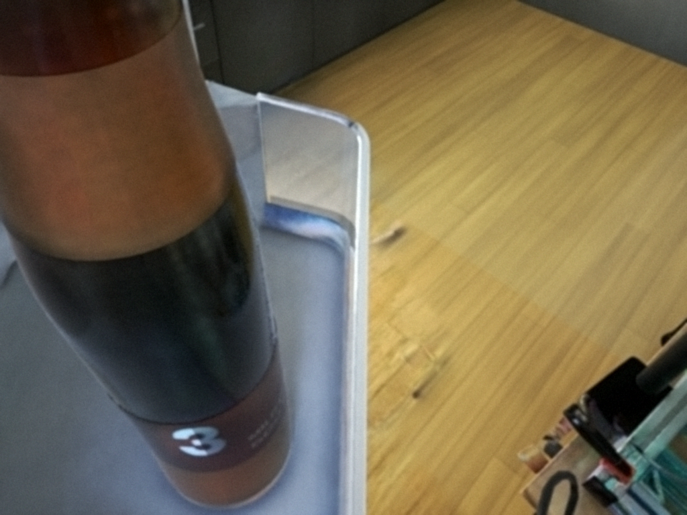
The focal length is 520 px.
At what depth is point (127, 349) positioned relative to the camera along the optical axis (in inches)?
4.97

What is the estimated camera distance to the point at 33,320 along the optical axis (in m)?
0.29

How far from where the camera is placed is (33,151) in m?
0.09

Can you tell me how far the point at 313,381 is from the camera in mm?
278

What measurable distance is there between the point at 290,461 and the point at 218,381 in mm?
120

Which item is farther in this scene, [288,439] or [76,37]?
[288,439]

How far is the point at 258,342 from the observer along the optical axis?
0.16 metres

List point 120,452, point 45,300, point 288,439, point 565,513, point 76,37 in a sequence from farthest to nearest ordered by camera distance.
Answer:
point 565,513 → point 120,452 → point 288,439 → point 45,300 → point 76,37

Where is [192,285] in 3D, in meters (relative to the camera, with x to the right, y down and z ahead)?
(-0.034, 0.007, 0.120)

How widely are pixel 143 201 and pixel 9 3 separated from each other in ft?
0.13

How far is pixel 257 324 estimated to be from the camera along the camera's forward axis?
0.500 feet

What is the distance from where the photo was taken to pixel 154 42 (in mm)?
87

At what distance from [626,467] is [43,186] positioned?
2.539 feet

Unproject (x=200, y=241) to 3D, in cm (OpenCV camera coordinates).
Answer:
(-3.1, -0.3, 11.5)

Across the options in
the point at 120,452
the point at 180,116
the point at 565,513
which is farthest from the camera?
the point at 565,513

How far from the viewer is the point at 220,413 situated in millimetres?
162

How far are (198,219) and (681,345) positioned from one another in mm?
746

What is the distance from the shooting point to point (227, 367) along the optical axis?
0.487ft

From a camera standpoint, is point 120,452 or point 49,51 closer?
point 49,51

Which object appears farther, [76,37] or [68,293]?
[68,293]

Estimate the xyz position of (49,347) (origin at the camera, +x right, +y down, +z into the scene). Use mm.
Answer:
(-159, 48, 283)

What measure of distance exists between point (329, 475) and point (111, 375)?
0.14 m

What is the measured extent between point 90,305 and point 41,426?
0.18 meters
